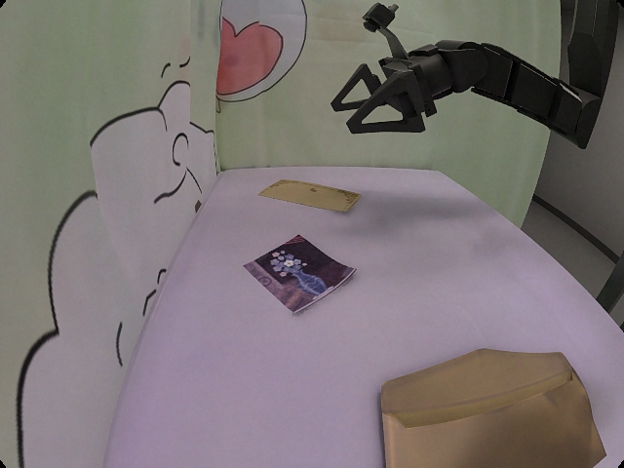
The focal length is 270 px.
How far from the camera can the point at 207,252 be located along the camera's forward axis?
325 mm

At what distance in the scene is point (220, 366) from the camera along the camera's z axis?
0.619 feet

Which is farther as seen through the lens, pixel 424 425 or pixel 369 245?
pixel 369 245

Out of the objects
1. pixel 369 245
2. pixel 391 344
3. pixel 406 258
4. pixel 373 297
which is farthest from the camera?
pixel 369 245

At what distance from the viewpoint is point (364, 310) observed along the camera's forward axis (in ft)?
0.819

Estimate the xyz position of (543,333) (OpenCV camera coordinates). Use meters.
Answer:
(0.258, 0.111, 0.201)

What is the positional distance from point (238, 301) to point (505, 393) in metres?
0.267

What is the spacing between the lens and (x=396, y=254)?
0.333m

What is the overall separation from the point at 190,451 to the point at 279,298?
0.167 metres

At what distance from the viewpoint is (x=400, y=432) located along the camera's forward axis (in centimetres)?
13.5

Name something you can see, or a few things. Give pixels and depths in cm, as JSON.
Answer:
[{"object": "cream letter paper", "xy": [314, 192], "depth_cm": 49.6}]

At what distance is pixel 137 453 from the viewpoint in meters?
0.110

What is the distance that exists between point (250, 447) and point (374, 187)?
504mm

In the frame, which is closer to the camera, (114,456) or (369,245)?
(114,456)

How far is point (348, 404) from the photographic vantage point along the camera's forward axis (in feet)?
0.543

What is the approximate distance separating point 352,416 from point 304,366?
5.7cm

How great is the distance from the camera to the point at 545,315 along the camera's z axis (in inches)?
8.78

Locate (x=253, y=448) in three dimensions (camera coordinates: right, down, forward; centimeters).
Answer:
(-3.8, 14.2, 13.3)
